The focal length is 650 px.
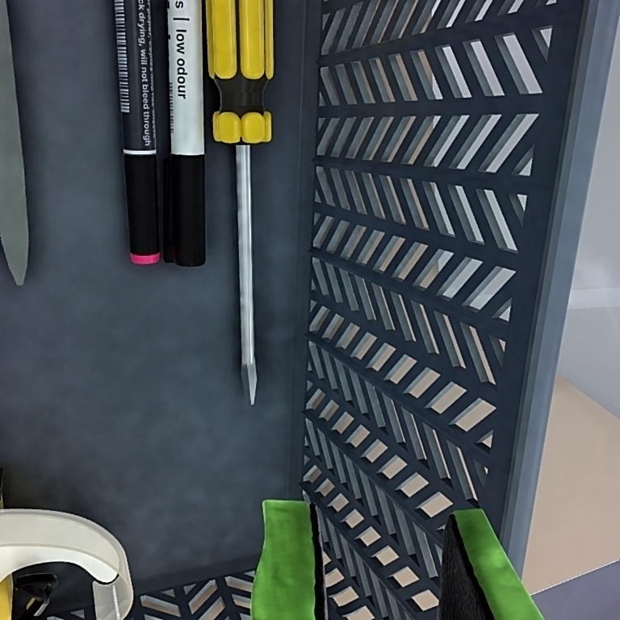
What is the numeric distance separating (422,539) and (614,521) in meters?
0.232

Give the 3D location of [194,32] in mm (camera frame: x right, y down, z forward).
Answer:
(-36, -85, 199)

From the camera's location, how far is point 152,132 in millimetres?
206

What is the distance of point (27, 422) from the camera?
228 mm

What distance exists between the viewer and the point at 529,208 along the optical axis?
0.138 m

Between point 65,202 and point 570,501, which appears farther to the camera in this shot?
point 570,501

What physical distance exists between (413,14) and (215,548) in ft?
0.710

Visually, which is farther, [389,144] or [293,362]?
[293,362]

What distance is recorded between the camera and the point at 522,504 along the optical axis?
5.95 inches

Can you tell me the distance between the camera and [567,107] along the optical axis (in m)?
0.126

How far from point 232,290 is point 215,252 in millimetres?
16

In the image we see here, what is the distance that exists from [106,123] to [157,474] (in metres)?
0.132

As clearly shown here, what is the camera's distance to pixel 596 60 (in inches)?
4.74

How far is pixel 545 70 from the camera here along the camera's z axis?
0.131 metres

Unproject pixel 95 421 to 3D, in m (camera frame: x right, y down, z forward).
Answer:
(-0.079, 0.041, 0.237)

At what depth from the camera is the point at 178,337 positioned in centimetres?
23.9

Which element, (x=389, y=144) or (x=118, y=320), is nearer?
(x=389, y=144)
